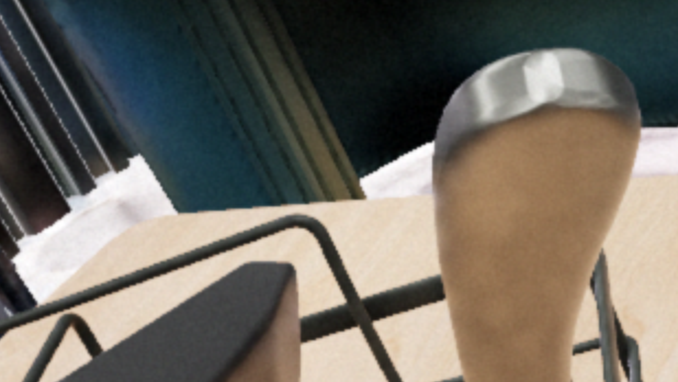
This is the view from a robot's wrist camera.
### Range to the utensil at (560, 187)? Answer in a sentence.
The camera depth at the utensil at (560, 187) is 11.4 centimeters.

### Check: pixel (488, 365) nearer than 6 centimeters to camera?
No

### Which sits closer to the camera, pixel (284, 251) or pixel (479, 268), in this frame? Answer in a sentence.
Between pixel (284, 251) and pixel (479, 268), the one more in the foreground is pixel (479, 268).

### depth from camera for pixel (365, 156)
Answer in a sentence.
Measured from the camera, pixel (365, 156) is 179.5 centimeters away.

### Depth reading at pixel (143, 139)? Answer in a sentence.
From the viewpoint of this photo, pixel (143, 139) is 161.7 centimeters away.

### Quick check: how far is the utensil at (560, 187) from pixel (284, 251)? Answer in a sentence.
The distance from the utensil at (560, 187) to pixel (284, 251) is 52.2 centimeters.

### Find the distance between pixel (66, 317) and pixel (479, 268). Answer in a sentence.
Measured point to point, pixel (66, 317) and pixel (479, 268) are 16.4 centimeters apart.

